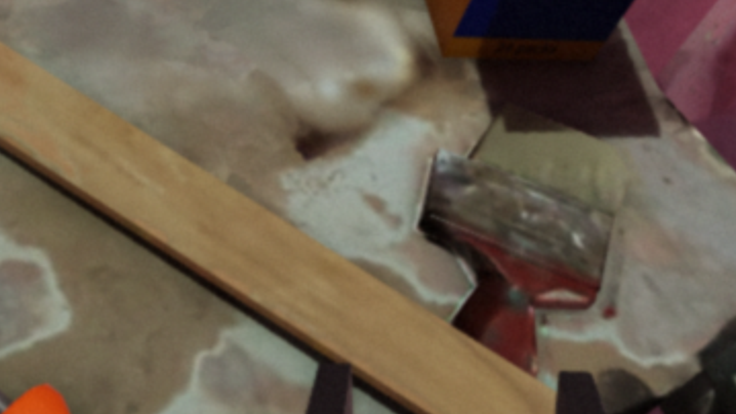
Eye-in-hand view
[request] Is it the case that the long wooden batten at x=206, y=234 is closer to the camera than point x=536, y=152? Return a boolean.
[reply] True
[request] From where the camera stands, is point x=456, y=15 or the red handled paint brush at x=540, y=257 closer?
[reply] The red handled paint brush at x=540, y=257.
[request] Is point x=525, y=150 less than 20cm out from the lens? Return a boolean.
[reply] False
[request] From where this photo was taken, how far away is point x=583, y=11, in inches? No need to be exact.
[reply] 17in.
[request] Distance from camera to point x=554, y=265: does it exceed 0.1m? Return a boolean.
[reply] True
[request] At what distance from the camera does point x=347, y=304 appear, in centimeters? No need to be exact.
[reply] 31cm.
